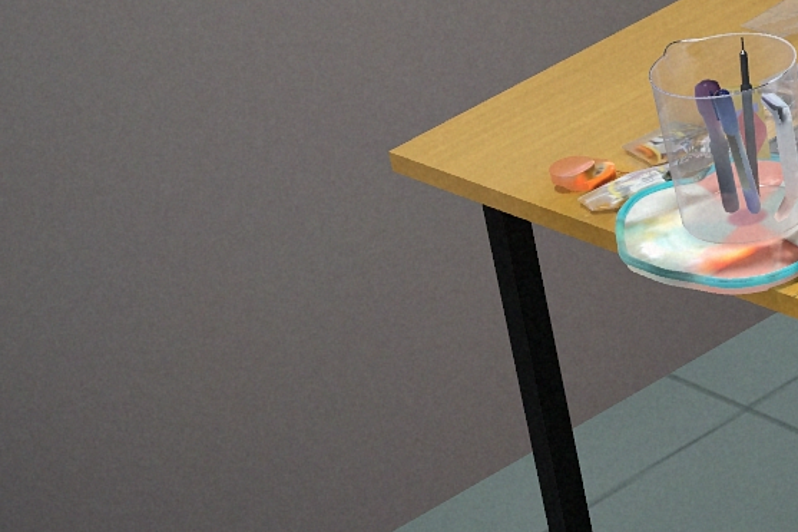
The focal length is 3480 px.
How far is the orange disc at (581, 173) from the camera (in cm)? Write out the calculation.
Real span ≈ 5.7 cm
Edges: (550, 173), (615, 173)
Span in the image = 615 − 550 = 65 px
Distance = focal length × real span / span in the image = 3480 × 5.7 / 65 = 305.2 cm
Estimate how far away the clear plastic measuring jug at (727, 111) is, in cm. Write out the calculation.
Real span ≈ 18.1 cm
Edges: (719, 34), (741, 243)
Span in the image = √((741 − 719)² + (243 − 34)²) = 210 px
Distance = focal length × real span / span in the image = 3480 × 18.1 / 210 = 299.9 cm
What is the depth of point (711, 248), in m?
2.863
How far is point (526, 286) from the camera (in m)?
3.244
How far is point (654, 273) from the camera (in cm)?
284.4
